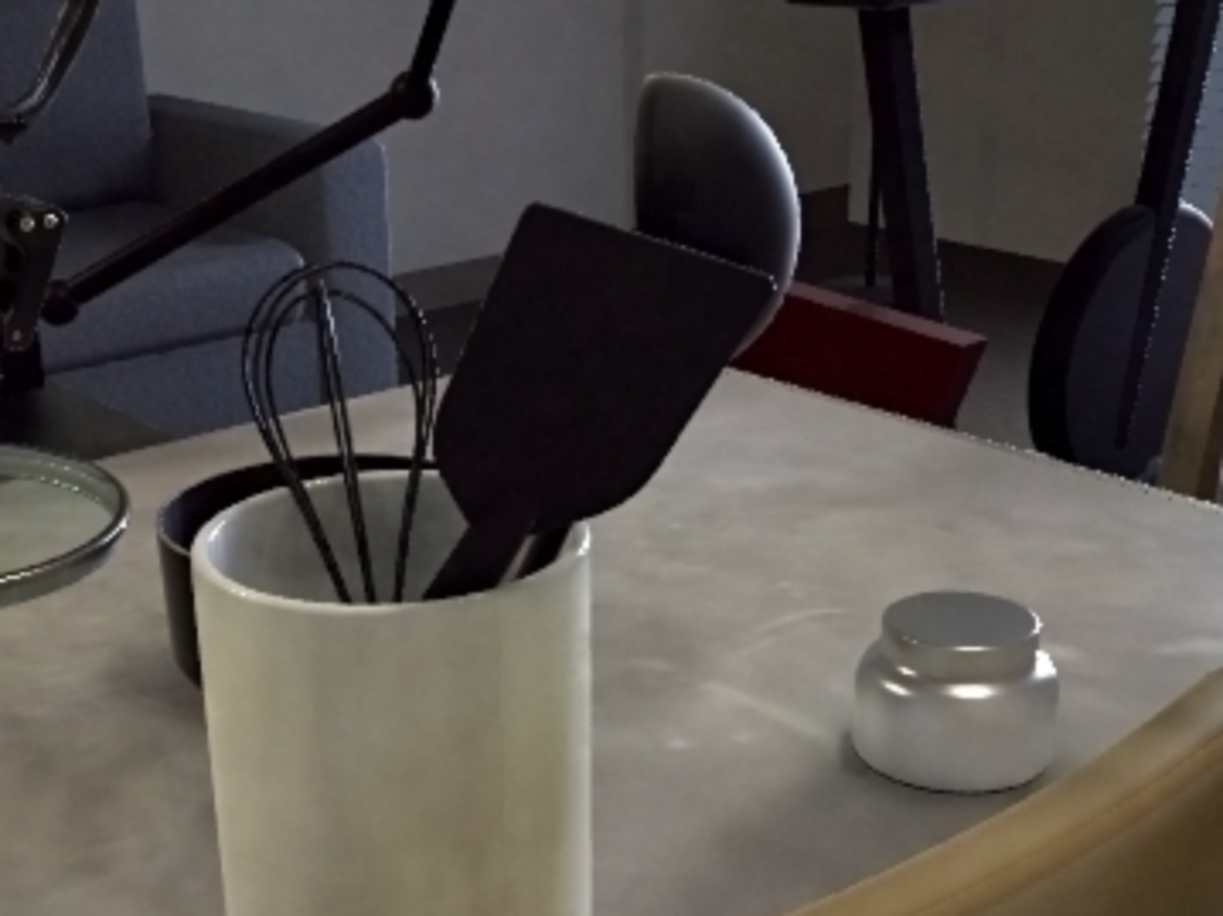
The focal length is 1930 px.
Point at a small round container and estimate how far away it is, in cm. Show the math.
Location: (982, 737)
Edge pixels: (855, 710), (1056, 727)
Size in pixels = √((1056 − 855)² + (727 − 710)²) = 202 px
True size ≈ 8.0 cm
Depth = focal length × true size ÷ size in pixels = 1930 × 8.0 ÷ 202 = 76.4 cm
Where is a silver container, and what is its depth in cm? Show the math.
Location: (972, 624)
Edge pixels: (882, 636), (1038, 636)
Size in pixels = 1038 − 882 = 156 px
True size ≈ 6.1 cm
Depth = focal length × true size ÷ size in pixels = 1930 × 6.1 ÷ 156 = 75.5 cm
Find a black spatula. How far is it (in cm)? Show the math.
Location: (553, 393)
Edge pixels: (450, 376), (660, 466)
Size in pixels = √((660 − 450)² + (466 − 376)²) = 228 px
True size ≈ 6.3 cm
Depth = focal length × true size ÷ size in pixels = 1930 × 6.3 ÷ 228 = 53.3 cm
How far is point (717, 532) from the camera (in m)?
1.08
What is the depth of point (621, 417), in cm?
50.9
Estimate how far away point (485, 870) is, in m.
0.57
